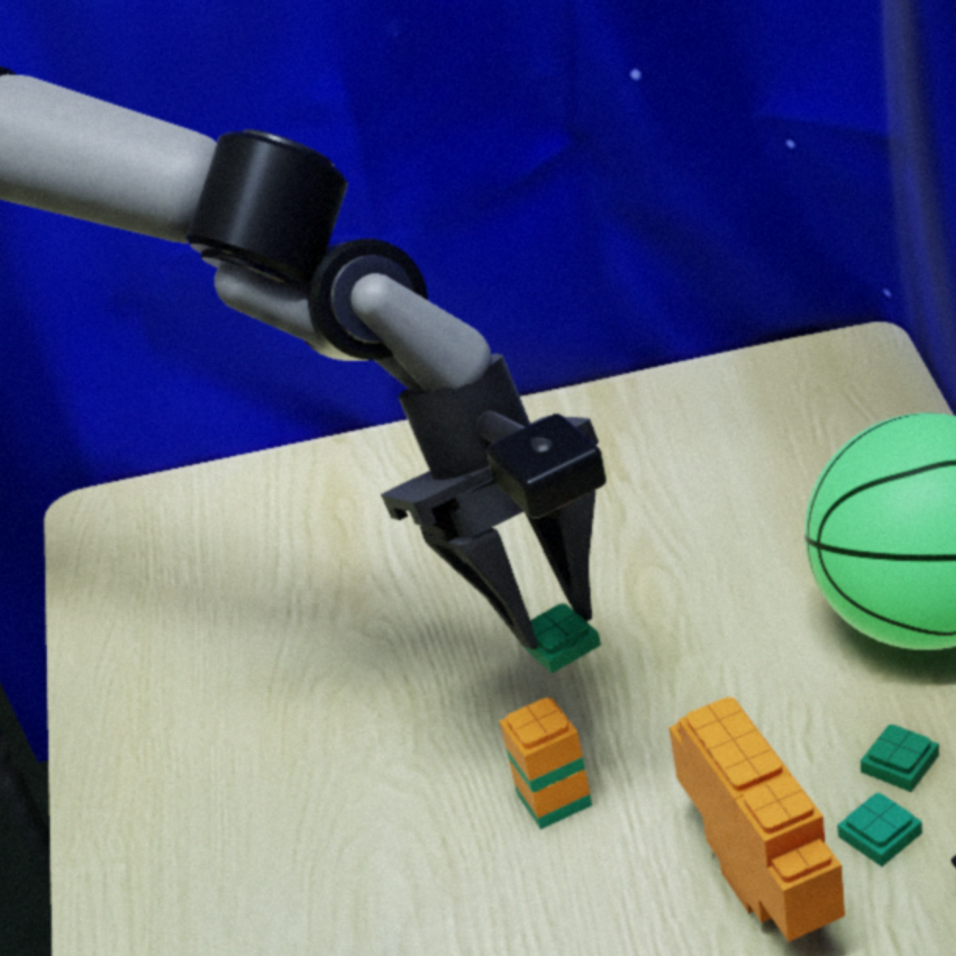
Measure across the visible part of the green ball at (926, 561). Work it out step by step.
Physical span ≈ 13.2 cm
Edge pixels: (926, 412), (926, 649)
Span in pixels = 649 − 412 = 237 px
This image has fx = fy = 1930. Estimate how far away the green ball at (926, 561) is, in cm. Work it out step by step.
Distance from the camera = focal length × physical span / span in pixels = 1930 × 13.2 / 237 = 107.5 cm
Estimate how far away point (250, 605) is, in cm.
122.0
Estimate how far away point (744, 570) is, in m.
1.20
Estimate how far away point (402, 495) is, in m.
0.97
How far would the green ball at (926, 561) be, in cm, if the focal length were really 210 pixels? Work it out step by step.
Distance from the camera = focal length × physical span / span in pixels = 210 × 13.2 / 237 = 11.7 cm
